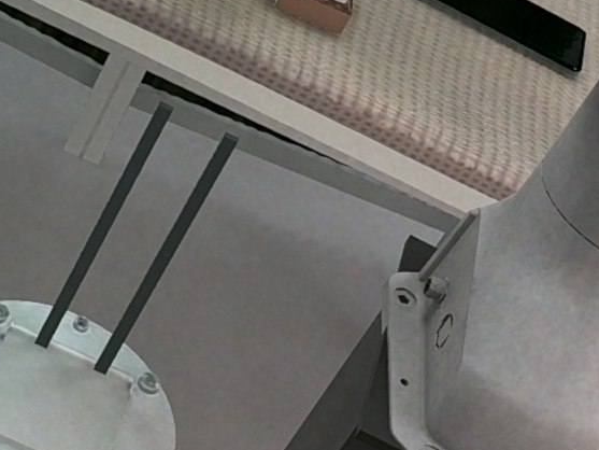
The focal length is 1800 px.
**Question:** Find the distance between pixel [311, 449] and pixel [100, 67].
(a) 1.63 m
(b) 2.52 m
(c) 1.06 m
**Answer:** c

**Question:** What's the depth of pixel [571, 51] in this frame?
(a) 0.91 m
(b) 0.55 m
(c) 1.51 m
**Answer:** c

**Question:** Depth comparison between pixel [100, 67] and pixel [318, 38]: which is farther?
(a) pixel [100, 67]
(b) pixel [318, 38]
**Answer:** a

**Question:** Which is farther out, pixel [457, 250] or pixel [586, 23]?
(a) pixel [586, 23]
(b) pixel [457, 250]
**Answer:** a

**Question:** Find the distance between pixel [356, 443] and the camera.
(a) 0.30 m
(b) 1.18 m
(c) 0.59 m
**Answer:** b

**Question:** Pixel [311, 449] — depth?
(a) 1.28 m
(b) 1.88 m
(c) 0.59 m
(d) 0.87 m
**Answer:** a

